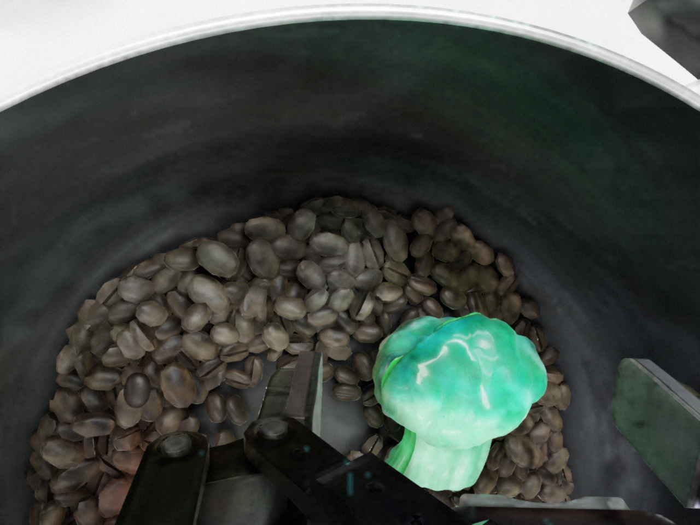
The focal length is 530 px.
- Please estimate how far the beans at (356, 297) lies from the bean at (137, 382).
- 7.4 centimeters.
- Longest side of the bean at (137, 382) — how long?
- 1.1 centimeters.
- What's the depth of the bean at (137, 382) in this frame?
- 16.2 centimeters.
- Where along the depth axis is the beans at (356, 297), counting from the camera?
- 18.1 centimeters.
